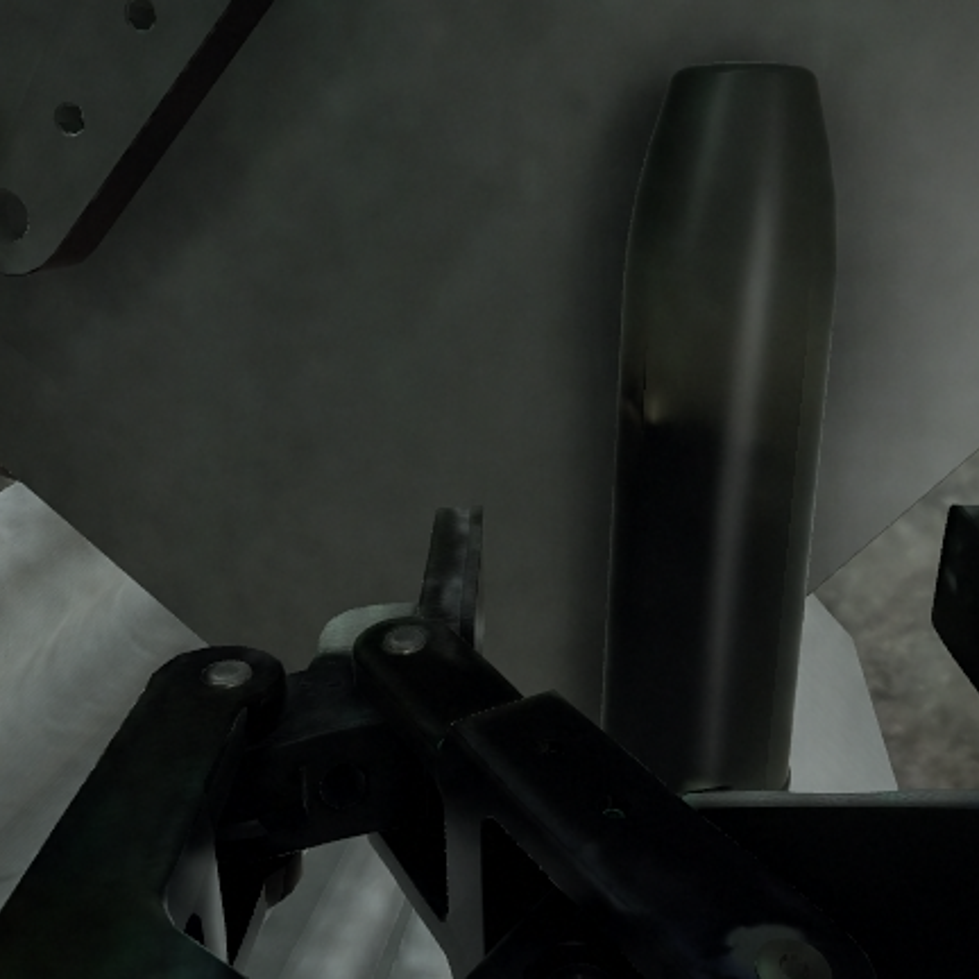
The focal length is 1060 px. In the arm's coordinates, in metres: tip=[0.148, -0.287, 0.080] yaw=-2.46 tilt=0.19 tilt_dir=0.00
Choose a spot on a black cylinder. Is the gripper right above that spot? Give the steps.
Black cylinder: at (690, 721)
Spot straight below the gripper: (696, 508)
Error right in the picture ≈ 0.002 m
Error up in the picture ≈ -0.042 m
Picture right, in the arm's axes = (cos(yaw), sin(yaw)) = (cos(-2.46), sin(-2.46)) = (-0.777, -0.630)
Picture up, in the arm's axes = (-sin(yaw), cos(yaw)) = (0.630, -0.777)
Move = error right * picture right + error up * picture up = 0.002 * (-0.777, -0.630) + (-0.042) * (0.630, -0.777) = (-0.028, 0.031) m
Goal = tip + move = (0.148, -0.287) + (-0.028, 0.031) = (0.120, -0.256) m
Length of the move = sqrt((-0.028)^2 + 0.031^2) = 0.042 m
Lined up (within 0.02 m)? 0.042 >= 0.02, so no
